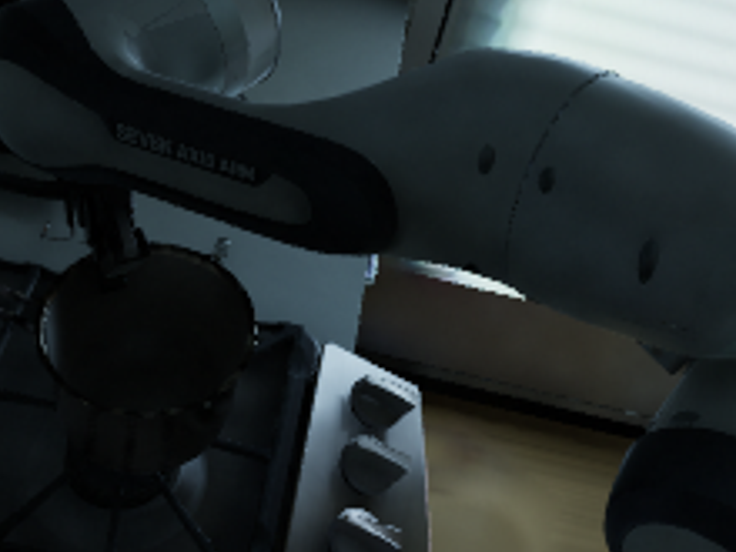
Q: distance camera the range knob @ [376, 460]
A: That's 89 centimetres.
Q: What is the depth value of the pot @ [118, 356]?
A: About 88 centimetres.
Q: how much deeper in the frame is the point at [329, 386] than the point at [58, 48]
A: The point at [329, 386] is farther by 44 centimetres.
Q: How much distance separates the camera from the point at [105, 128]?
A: Maybe 51 centimetres.
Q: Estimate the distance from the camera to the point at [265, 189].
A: It's about 47 centimetres away.
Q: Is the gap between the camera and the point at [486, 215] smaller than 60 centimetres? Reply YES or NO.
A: YES
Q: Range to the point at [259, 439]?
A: Close to 94 centimetres.
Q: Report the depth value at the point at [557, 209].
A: Roughly 43 centimetres.
